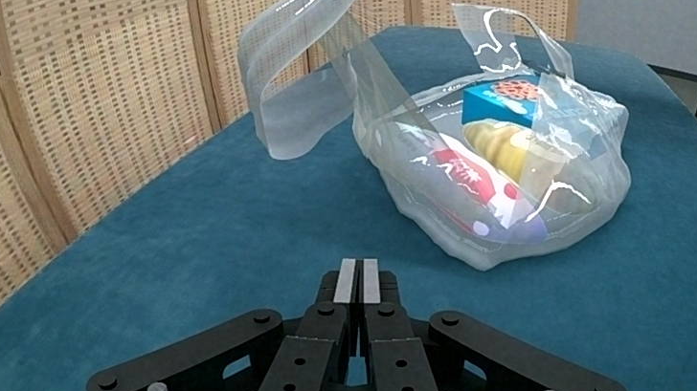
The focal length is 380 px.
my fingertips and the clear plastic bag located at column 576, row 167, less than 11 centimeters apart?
No.

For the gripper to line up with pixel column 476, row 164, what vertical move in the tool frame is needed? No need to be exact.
Up by 2 centimeters.

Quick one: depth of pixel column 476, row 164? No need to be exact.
Approximately 30 centimeters.

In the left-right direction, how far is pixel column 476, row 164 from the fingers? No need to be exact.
Right by 9 centimeters.

